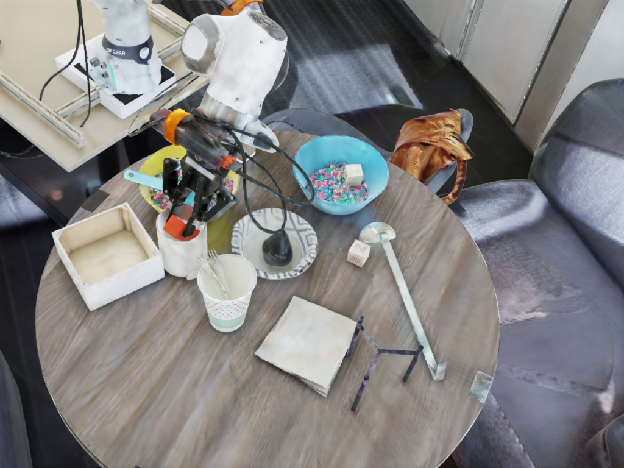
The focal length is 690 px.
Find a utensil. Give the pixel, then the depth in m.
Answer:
[142,181], 1.190 m

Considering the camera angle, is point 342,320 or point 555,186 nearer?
point 342,320

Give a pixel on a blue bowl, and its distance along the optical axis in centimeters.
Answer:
[378,171], 129.3 centimeters

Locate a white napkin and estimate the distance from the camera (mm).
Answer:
(309, 345), 1085 mm

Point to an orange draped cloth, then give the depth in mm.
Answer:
(433, 145), 1705 mm

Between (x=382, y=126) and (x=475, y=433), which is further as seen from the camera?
(x=382, y=126)

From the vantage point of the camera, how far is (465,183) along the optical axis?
2805 mm

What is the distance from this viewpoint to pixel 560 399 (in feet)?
5.933

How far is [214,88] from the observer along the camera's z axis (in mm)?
1011

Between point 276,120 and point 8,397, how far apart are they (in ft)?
3.931

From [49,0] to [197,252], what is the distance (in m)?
1.355

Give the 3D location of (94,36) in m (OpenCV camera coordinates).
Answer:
(-0.626, -0.566, 1.983)

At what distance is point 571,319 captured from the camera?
6.435 feet

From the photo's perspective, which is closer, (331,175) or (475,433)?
(331,175)

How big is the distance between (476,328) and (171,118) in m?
0.599

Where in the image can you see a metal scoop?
(368, 233)

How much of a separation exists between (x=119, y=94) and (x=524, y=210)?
1.290m

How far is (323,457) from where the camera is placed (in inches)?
39.10

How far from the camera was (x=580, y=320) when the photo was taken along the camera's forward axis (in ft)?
6.440

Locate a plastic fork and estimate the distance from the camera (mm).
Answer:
[219,270], 1061 mm

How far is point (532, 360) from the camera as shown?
1.872 meters

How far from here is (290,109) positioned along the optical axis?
7.839ft

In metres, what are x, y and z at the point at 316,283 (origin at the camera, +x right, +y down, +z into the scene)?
(0.008, 0.085, 1.180)
